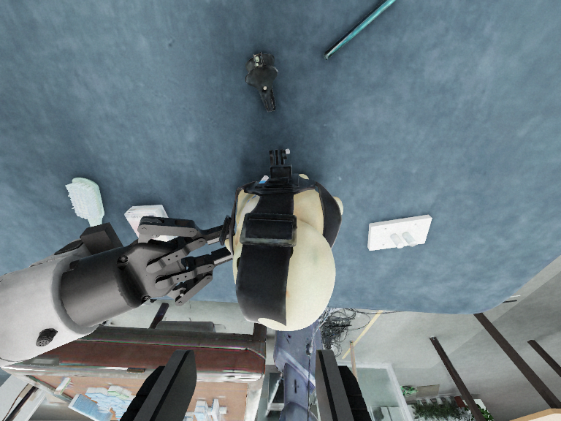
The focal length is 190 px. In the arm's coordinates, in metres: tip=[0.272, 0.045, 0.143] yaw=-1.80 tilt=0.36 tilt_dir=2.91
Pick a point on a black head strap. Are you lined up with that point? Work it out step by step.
Black head strap: pixel (265, 291)
Going straight down, the gripper lands at: (263, 273)
Gap right in the picture ≈ 0.002 m
Gap up in the picture ≈ -0.008 m
Picture right, in the arm's axes = (cos(yaw), sin(yaw)) = (cos(-1.80), sin(-1.80)) = (-0.227, -0.974)
Picture up, in the arm's axes = (-sin(yaw), cos(yaw)) = (0.974, -0.227)
Move = gap right * picture right + gap up * picture up = 0.002 * (-0.227, -0.974) + (-0.008) * (0.974, -0.227) = (-0.008, 0.000) m
New position = tip + move = (0.272, 0.045) + (-0.008, 0.000) = (0.264, 0.045) m
Distance to move = sqrt((-0.008)^2 + 0.000^2) = 0.008 m
Lined up (within 0.02 m)? 0.008 < 0.02, so yes
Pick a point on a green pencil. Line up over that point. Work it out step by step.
Green pencil: pixel (363, 23)
Going straight down, the gripper lands at: (263, 273)
Gap right in the picture ≈ 0.095 m
Gap up in the picture ≈ 0.156 m
Picture right, in the arm's axes = (cos(yaw), sin(yaw)) = (cos(-1.80), sin(-1.80)) = (-0.227, -0.974)
Picture up, in the arm's axes = (-sin(yaw), cos(yaw)) = (0.974, -0.227)
Move = gap right * picture right + gap up * picture up = 0.095 * (-0.227, -0.974) + 0.156 * (0.974, -0.227) = (0.130, -0.128) m
New position = tip + move = (0.272, 0.045) + (0.130, -0.128) = (0.402, -0.083) m
Distance to move = sqrt(0.130^2 + (-0.128)^2) = 0.182 m
Lined up before moving (within 0.02 m)? 0.182 >= 0.02, so no
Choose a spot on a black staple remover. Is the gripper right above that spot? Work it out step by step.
Black staple remover: pixel (258, 77)
Going straight down, the gripper lands at: (263, 273)
Gap right in the picture ≈ -0.010 m
Gap up in the picture ≈ 0.111 m
Picture right, in the arm's axes = (cos(yaw), sin(yaw)) = (cos(-1.80), sin(-1.80)) = (-0.227, -0.974)
Picture up, in the arm's axes = (-sin(yaw), cos(yaw)) = (0.974, -0.227)
Move = gap right * picture right + gap up * picture up = -0.010 * (-0.227, -0.974) + 0.111 * (0.974, -0.227) = (0.110, -0.015) m
New position = tip + move = (0.272, 0.045) + (0.110, -0.015) = (0.382, 0.030) m
Distance to move = sqrt(0.110^2 + (-0.015)^2) = 0.111 m
Lined up (within 0.02 m)? 0.111 >= 0.02, so no
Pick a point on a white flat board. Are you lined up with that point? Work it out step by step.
White flat board: pixel (383, 231)
Going straight down, the gripper lands at: (263, 273)
Gap right in the picture ≈ 0.194 m
Gap up in the picture ≈ -0.113 m (measured in the arm's xy plane; from this camera angle, the point appears above the landing spot)
Picture right, in the arm's axes = (cos(yaw), sin(yaw)) = (cos(-1.80), sin(-1.80)) = (-0.227, -0.974)
Picture up, in the arm's axes = (-sin(yaw), cos(yaw)) = (0.974, -0.227)
Move = gap right * picture right + gap up * picture up = 0.194 * (-0.227, -0.974) + (-0.113) * (0.974, -0.227) = (-0.154, -0.163) m
New position = tip + move = (0.272, 0.045) + (-0.154, -0.163) = (0.118, -0.118) m
Distance to move = sqrt((-0.154)^2 + (-0.163)^2) = 0.224 m
Lined up (within 0.02 m)? 0.224 >= 0.02, so no
